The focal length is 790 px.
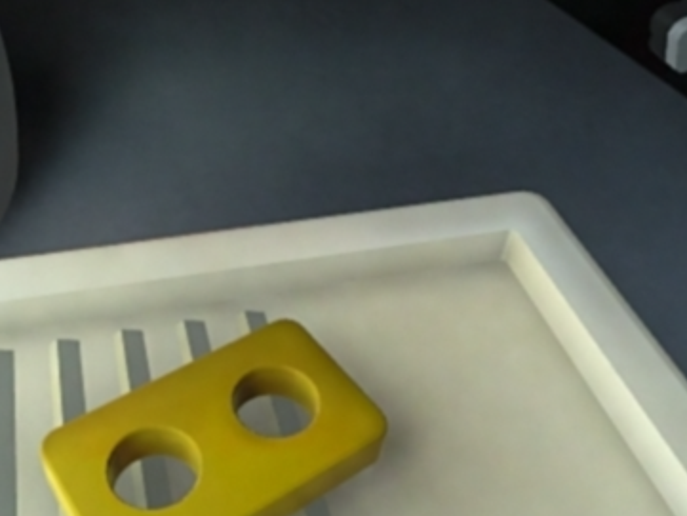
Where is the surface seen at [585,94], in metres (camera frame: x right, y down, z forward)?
(0.154, -0.106, 0.532)

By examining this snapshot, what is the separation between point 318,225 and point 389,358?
3.0 centimetres

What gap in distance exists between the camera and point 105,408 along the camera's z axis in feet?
0.36

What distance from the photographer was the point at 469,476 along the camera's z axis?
0.13m

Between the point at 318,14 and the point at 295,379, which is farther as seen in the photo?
the point at 318,14

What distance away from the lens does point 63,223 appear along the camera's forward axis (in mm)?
391

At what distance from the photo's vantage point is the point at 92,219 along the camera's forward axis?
0.40 m

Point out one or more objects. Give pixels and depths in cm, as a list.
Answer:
- yellow block (271, 360): 12.0 cm

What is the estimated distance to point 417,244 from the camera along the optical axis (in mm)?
155

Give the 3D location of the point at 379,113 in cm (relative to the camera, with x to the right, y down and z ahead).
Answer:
(2.1, -8.9, 49.4)

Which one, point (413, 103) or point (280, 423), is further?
point (413, 103)

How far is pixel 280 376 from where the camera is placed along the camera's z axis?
121 millimetres

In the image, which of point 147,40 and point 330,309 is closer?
point 330,309

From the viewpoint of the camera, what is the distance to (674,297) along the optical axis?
40.1 centimetres

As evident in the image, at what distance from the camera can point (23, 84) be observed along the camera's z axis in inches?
18.85

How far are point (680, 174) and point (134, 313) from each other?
409 millimetres

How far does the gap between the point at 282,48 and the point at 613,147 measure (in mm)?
221
